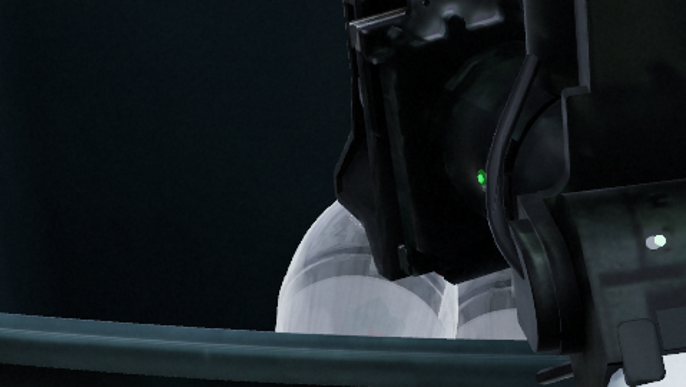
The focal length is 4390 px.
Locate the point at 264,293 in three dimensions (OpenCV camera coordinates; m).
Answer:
(-0.031, 0.039, 1.729)

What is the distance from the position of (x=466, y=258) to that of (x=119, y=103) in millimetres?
285

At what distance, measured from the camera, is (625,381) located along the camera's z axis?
1227 mm

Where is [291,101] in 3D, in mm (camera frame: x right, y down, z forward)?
(-20, -35, 1666)

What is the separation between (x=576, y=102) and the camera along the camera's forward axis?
1278 millimetres

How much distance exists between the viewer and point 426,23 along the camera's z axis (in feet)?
4.564

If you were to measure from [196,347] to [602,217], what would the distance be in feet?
0.627

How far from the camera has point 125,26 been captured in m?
1.648

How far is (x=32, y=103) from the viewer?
1.674 m

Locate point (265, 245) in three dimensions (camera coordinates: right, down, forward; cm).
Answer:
(-3.0, 2.0, 171.4)

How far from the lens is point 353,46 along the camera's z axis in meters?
1.391

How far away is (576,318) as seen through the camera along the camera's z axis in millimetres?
1250

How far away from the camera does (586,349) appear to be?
4.123 feet

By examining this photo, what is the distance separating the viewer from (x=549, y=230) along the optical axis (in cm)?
126.8
